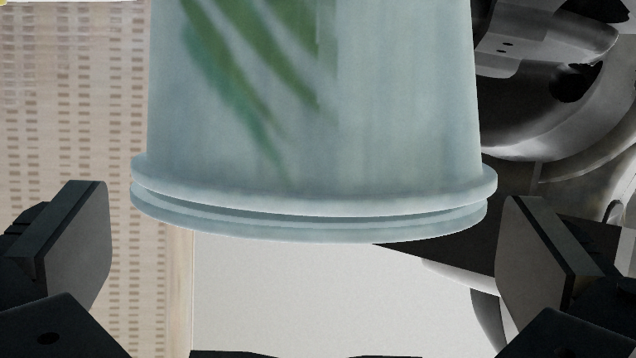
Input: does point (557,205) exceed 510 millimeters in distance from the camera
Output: no
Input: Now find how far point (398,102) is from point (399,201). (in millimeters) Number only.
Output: 16
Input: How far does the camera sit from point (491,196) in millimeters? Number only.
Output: 249
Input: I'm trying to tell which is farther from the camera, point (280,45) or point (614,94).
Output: point (614,94)
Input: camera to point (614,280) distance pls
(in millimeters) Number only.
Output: 111
